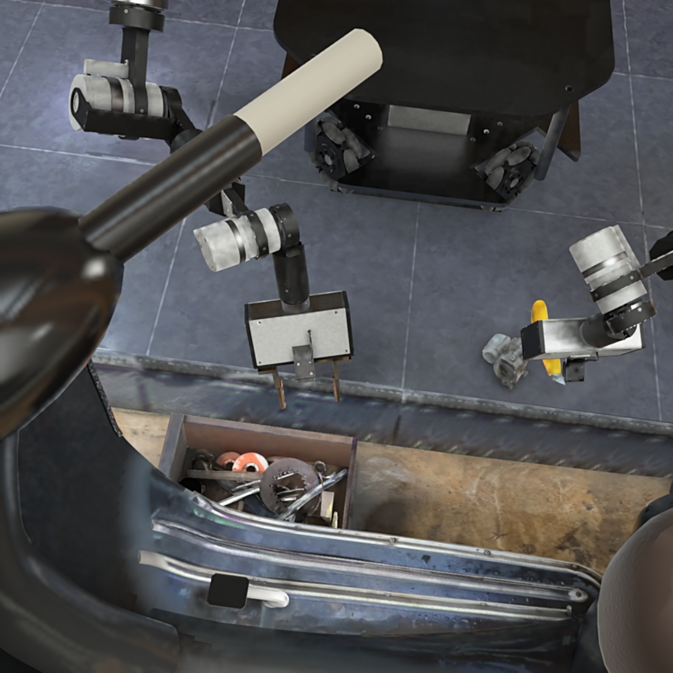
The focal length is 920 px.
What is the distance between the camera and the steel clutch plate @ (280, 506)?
About 1.48 m from the camera.

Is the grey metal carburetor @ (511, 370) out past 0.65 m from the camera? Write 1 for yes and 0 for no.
1

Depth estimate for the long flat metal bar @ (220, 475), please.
Estimated at 1.49 m.

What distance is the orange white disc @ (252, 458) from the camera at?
Depth: 1.51 m.

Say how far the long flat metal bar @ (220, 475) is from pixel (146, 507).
Looks like 0.39 m.

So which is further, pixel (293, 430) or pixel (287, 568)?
My answer is pixel (293, 430).

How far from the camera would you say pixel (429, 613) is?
Close to 1.17 m.

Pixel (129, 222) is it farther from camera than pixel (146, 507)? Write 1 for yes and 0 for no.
0

